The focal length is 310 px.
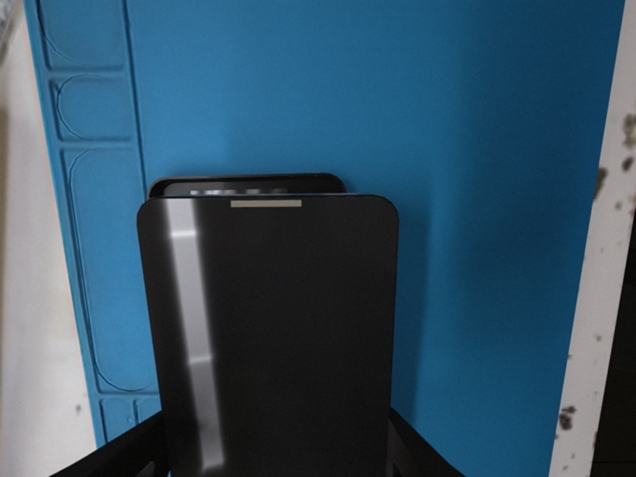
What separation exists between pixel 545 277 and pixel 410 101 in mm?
88

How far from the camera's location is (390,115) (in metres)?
0.111

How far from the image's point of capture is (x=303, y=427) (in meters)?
0.092

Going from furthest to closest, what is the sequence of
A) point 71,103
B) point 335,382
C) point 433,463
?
point 71,103 → point 335,382 → point 433,463

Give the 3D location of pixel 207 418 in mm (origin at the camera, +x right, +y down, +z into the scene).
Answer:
(-33, 54, 92)

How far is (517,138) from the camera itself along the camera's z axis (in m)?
0.112

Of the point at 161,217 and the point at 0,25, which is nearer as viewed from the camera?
the point at 161,217

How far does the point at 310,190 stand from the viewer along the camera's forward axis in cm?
11.4

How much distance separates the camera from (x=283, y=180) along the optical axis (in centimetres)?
11.4

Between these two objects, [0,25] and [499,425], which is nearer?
[0,25]

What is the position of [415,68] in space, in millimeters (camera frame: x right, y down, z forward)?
(35, -60, 108)

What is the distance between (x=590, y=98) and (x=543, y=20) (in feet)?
0.105

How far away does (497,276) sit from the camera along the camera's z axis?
122 millimetres

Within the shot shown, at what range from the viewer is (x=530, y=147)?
113 mm

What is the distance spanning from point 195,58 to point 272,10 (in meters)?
0.032

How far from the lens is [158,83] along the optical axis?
0.109 meters

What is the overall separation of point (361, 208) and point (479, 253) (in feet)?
0.224
